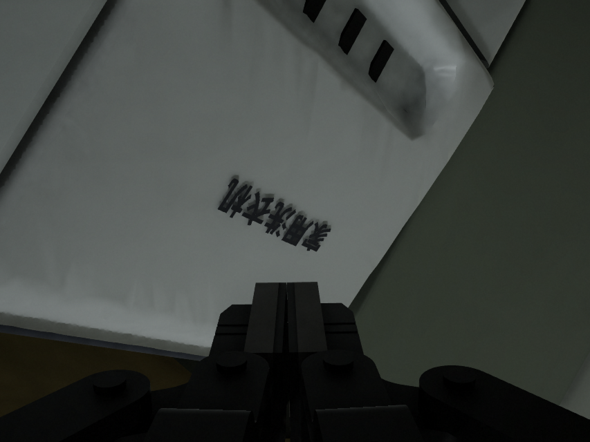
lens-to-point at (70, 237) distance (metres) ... 0.163
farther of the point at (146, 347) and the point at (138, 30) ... point at (146, 347)
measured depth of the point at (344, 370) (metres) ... 0.112
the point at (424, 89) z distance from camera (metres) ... 0.247
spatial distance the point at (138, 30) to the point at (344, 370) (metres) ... 0.082
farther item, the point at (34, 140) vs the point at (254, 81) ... point at (254, 81)
